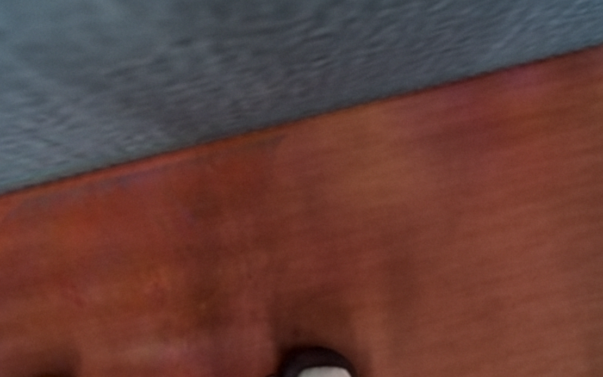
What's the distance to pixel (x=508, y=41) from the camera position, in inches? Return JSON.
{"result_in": 6.5}

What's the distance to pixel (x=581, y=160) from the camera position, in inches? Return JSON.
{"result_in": 7.5}

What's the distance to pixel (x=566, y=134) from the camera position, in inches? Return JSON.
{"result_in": 7.5}

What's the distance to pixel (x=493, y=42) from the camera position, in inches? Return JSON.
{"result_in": 6.3}

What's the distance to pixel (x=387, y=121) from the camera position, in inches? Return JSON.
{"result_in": 7.4}

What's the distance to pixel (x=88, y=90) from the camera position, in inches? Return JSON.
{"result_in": 4.4}

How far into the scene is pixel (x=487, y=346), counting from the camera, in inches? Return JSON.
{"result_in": 7.0}

